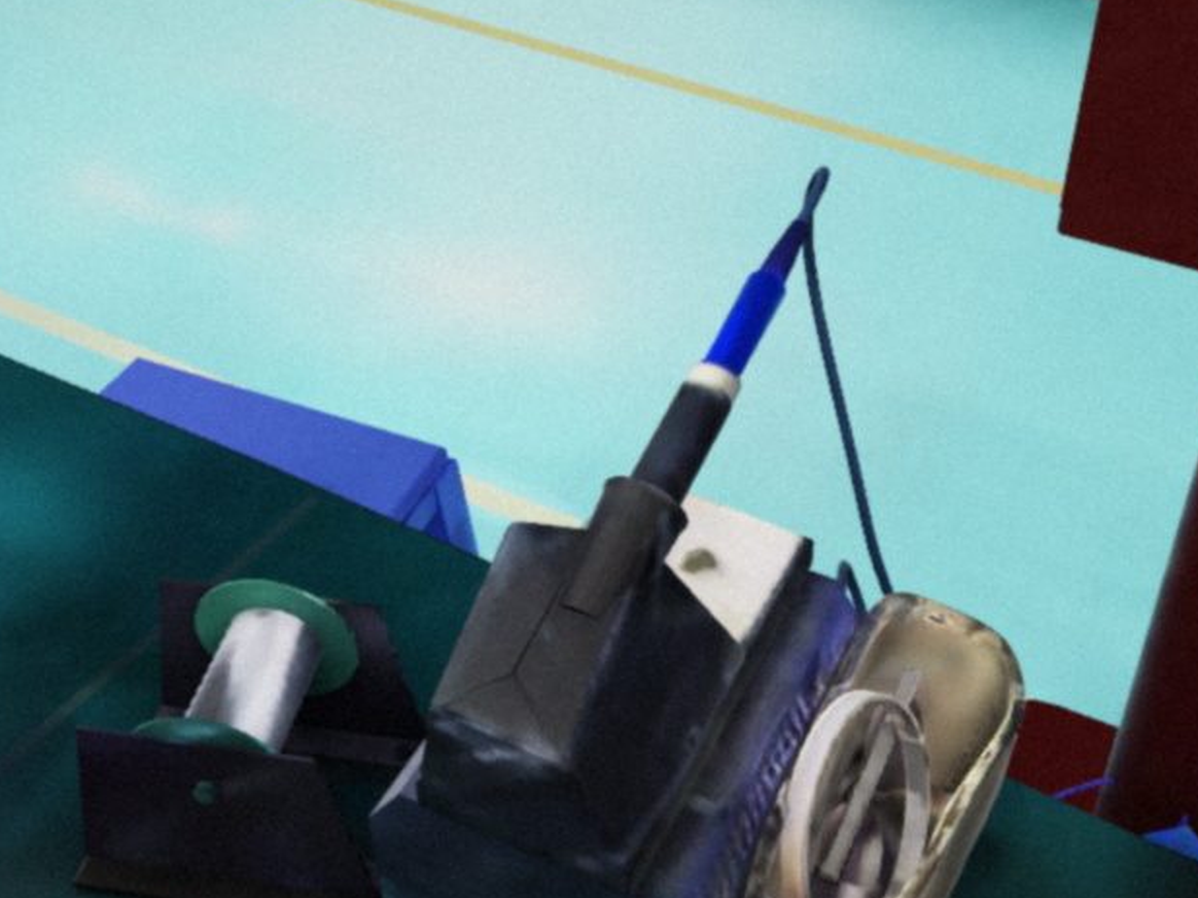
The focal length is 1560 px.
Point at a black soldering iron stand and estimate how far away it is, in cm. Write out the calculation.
Position in the image: (563, 704)
Edge pixels: (524, 851), (678, 501)
Span in pixels = sqrt((678 - 524)^2 + (851 - 501)^2) = 382 px
True span: about 11.2 cm
Distance = focal length * true span / span in pixels = 1560 * 11.2 / 382 = 45.7 cm
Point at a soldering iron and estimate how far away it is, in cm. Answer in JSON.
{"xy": [706, 381], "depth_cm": 51.6}
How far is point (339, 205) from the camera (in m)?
2.191
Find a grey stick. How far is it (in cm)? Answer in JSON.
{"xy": [878, 757], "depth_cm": 54.7}
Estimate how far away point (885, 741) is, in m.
0.550
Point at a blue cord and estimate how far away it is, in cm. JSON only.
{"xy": [810, 259], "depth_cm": 61.4}
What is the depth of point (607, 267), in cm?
208.8
